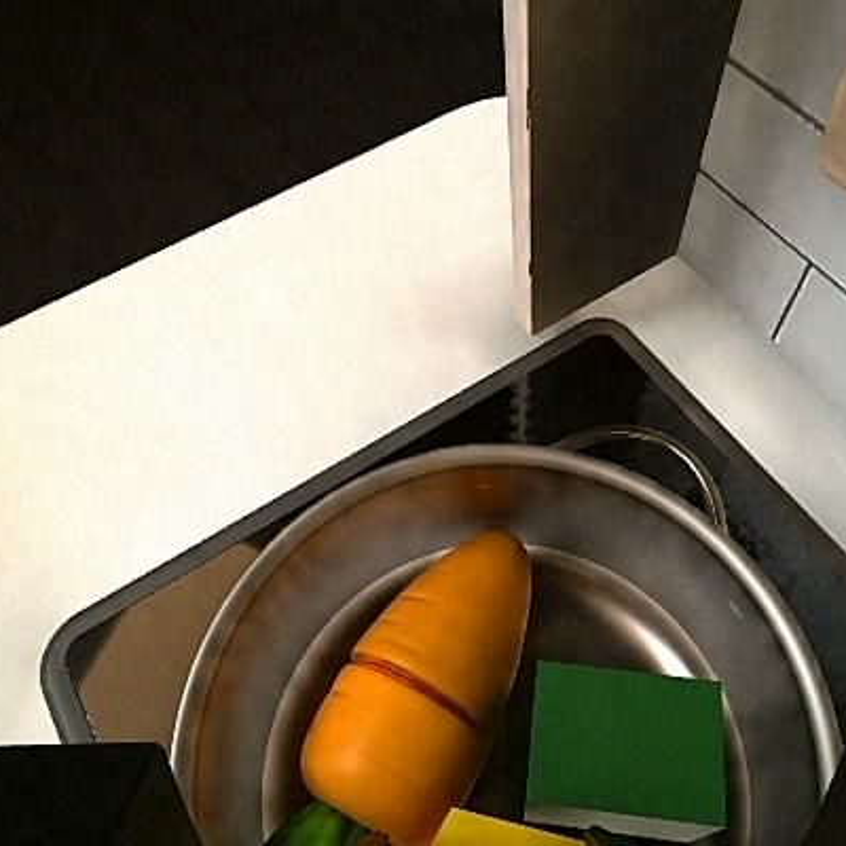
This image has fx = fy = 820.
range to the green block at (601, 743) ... 16.0 cm
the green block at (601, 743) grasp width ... 3.7 cm
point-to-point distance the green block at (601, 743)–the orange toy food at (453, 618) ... 4.0 cm
